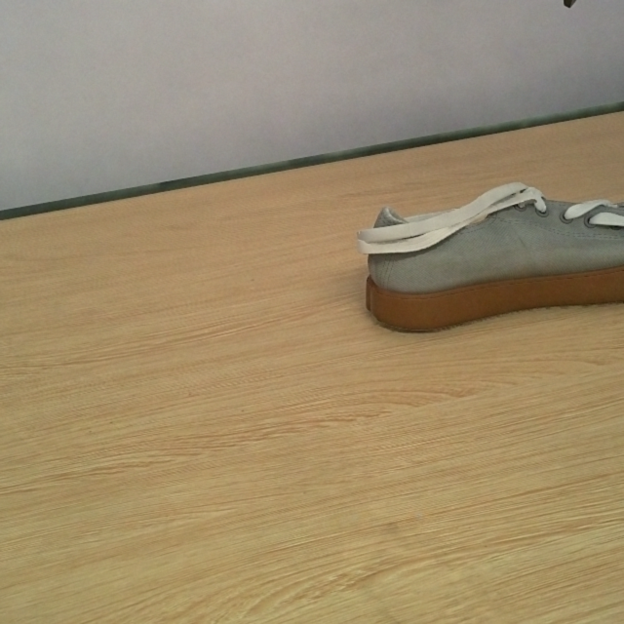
- measured depth of the surface at 592,399: 67.5 cm.
- the surface at 559,256 camera depth: 74.5 cm.
- est. distance the surface at 261,354 to the surface at 465,412: 14.4 cm.
- depth of the surface at 471,81: 105.2 cm.
- farthest of the surface at 580,92 and the surface at 471,267: The surface at 580,92.
